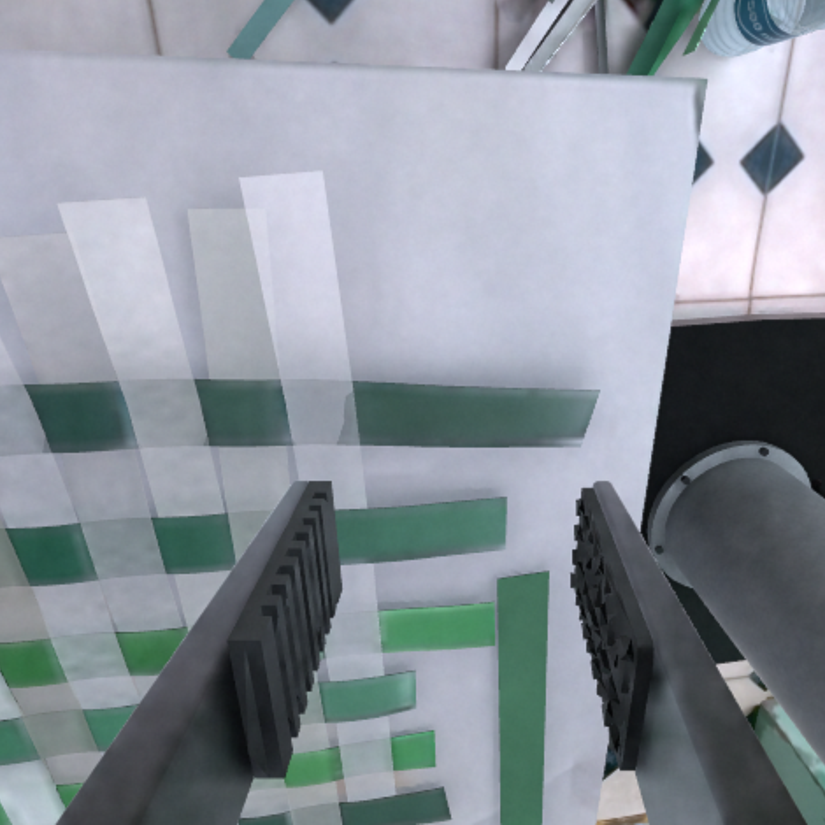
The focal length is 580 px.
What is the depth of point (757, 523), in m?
0.594
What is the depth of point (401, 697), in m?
0.199
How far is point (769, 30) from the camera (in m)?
0.481
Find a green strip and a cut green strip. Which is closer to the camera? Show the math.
Green strip: at (529, 685), depth: about 20.7 cm
Cut green strip: at (653, 32), depth: about 54.0 cm
Compare the depths: 20.7 < 54.0
Closer: green strip
